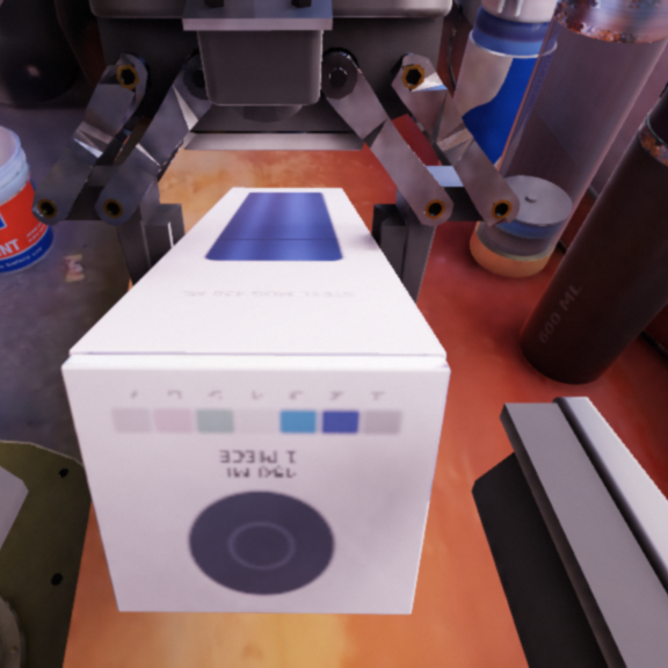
To grab the spot at pixel x=398, y=159, do I steer left or right?
A: right
B: left
A
To grab the black flask at pixel x=632, y=267, do I steer left or right?
A: left
B: right
B
To grab the spot at pixel x=48, y=223, do I steer left or right?
A: right
B: left
B
To grab the spot at pixel x=129, y=213, do I steer left or right?
A: right
B: left
B
how far ahead along the gripper direction is the black flask at pixel x=632, y=267
A: 17cm
B: 61cm
C: 115cm
D: 33cm
A
